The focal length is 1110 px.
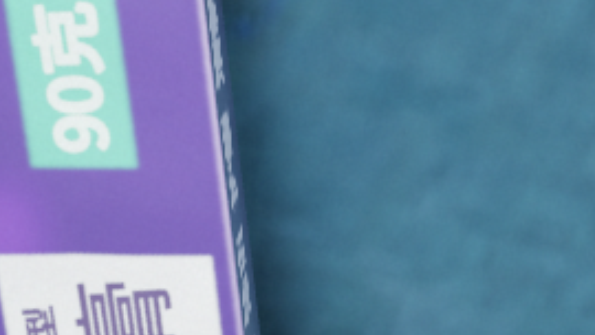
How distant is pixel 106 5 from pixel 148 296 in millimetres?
62

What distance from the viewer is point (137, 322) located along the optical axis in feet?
0.787

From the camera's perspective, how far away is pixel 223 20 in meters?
0.261

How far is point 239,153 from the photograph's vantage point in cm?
26.7

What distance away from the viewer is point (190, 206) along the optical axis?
0.769 feet

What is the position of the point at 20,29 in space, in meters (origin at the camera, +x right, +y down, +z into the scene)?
(-0.056, -0.028, 0.228)

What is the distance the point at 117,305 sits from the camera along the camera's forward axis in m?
0.239

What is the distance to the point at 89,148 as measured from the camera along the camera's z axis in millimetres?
232

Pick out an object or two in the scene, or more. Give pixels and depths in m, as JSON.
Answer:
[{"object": "purple box", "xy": [25, 115], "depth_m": 0.231}]

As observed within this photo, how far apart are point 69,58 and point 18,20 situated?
12mm

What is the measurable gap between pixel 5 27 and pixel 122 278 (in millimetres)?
57

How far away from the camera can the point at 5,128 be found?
0.232 meters

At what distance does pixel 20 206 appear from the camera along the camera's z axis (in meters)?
0.235

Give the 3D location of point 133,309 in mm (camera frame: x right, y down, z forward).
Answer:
(-35, 31, 239)

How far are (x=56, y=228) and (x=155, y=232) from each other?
0.021m
